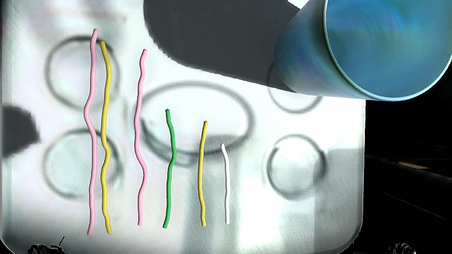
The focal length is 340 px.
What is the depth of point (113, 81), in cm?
21.8
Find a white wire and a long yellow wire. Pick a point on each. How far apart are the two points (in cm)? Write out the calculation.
White wire: pixel (227, 181), depth ≈ 23.0 cm
Long yellow wire: pixel (106, 163), depth ≈ 21.3 cm
Gap across the image ≈ 7.8 cm
Depth gap = 23.0 - 21.3 = 1.7 cm
Straight-line distance = sqrt(gap across the image^2 + depth gap^2) = sqrt(7.8^2 + 1.7^2) = 8.0 cm
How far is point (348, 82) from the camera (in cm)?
15.3
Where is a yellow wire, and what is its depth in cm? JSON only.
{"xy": [203, 138], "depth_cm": 22.6}
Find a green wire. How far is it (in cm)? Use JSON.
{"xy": [173, 137], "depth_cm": 22.2}
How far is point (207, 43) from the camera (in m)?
0.228
